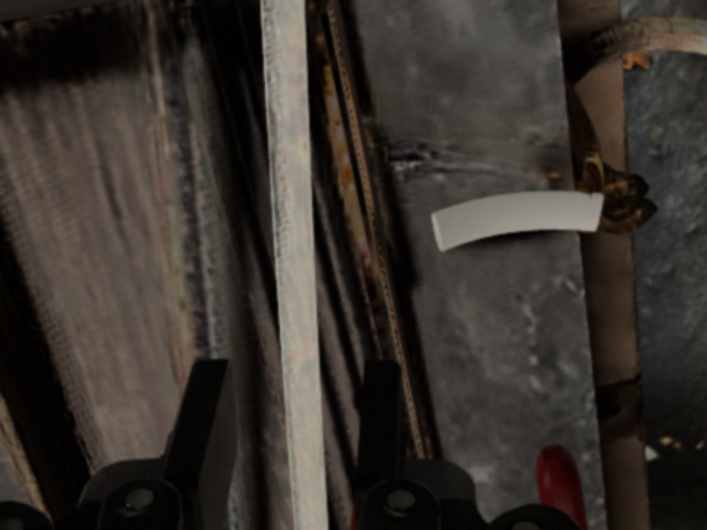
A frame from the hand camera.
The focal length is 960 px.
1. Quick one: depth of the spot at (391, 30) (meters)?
About 0.186 m
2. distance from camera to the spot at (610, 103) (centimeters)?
About 27.2 cm
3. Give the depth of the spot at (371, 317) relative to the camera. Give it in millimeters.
About 222 mm
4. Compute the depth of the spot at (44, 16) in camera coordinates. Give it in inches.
About 7.0 in
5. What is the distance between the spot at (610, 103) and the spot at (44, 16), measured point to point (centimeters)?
About 16.1 cm
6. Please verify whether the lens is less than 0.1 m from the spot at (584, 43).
No
